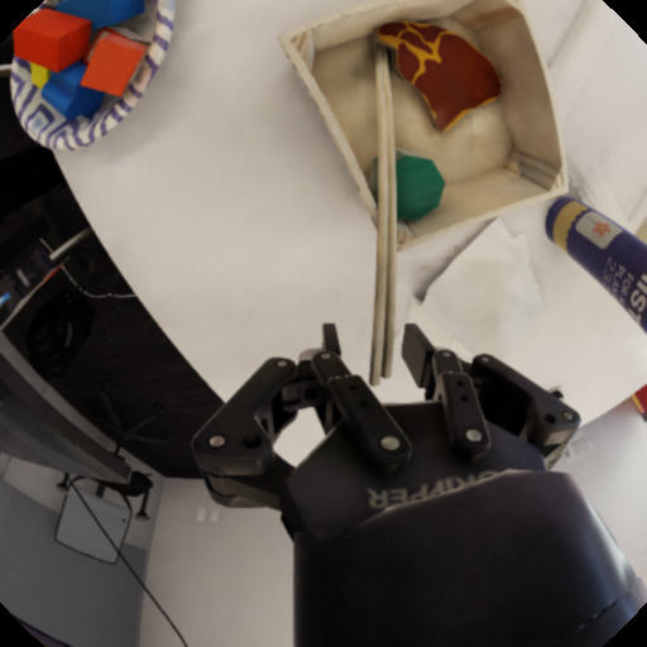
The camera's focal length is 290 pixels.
How far apart are the red cube at (110, 70) and the chopstick at (389, 286) in real space, point to point in m?
0.204 m

How far off is the backpack at (52, 338) from the spot at (461, 149) in m?
1.416 m

Camera distance of the red cube at (110, 70) in m?
0.086 m

If you stretched a string from the spot at (67, 230) straight to the spot at (220, 76), how long would it be in m?
1.309 m

